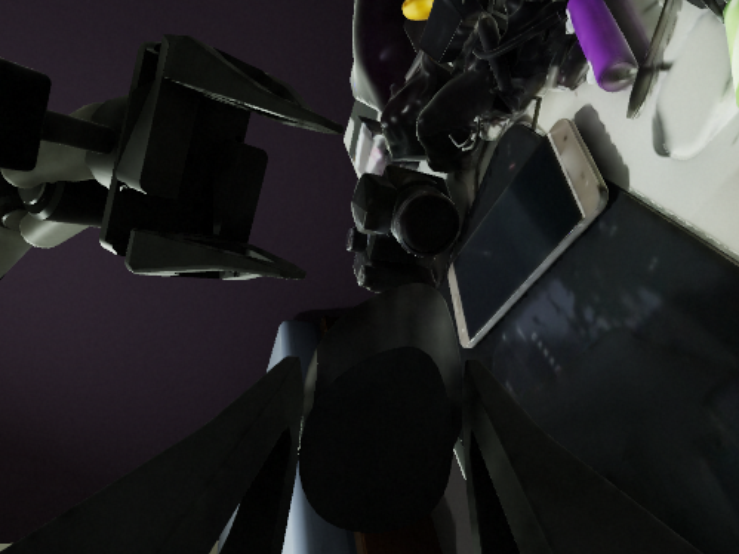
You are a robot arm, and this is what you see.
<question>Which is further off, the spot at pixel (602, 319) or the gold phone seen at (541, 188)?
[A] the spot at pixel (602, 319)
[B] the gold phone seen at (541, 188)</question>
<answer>B</answer>
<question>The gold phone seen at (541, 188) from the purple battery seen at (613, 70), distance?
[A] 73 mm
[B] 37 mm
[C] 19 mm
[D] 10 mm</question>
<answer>A</answer>
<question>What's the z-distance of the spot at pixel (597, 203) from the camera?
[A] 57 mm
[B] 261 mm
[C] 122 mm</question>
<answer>B</answer>
